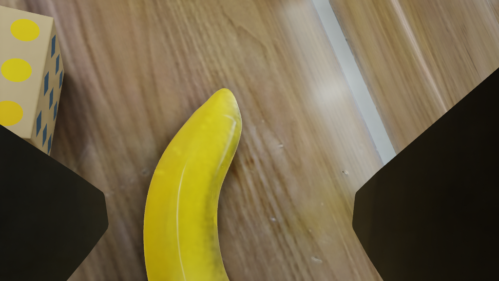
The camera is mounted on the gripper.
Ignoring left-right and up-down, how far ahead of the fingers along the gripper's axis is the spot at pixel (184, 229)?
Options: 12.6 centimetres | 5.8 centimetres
5.8 centimetres
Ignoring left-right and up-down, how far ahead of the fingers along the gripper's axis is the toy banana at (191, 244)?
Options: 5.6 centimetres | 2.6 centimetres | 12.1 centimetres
5.6 centimetres
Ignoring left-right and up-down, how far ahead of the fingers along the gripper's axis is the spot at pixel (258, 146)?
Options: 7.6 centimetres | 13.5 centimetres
13.5 centimetres
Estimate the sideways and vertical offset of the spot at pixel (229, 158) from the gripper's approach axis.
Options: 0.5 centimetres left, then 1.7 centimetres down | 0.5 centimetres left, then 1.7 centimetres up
0.5 centimetres left, then 1.7 centimetres down
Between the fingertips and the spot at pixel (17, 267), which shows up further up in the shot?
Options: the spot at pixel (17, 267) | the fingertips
the fingertips
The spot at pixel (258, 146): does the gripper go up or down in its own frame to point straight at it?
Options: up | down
down
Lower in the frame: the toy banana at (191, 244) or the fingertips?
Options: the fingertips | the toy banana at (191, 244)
the toy banana at (191, 244)
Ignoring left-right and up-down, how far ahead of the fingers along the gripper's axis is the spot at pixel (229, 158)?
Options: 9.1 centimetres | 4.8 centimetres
9.1 centimetres
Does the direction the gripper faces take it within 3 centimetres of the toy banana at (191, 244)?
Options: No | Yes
No
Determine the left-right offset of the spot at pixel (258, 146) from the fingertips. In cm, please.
1.2 centimetres right
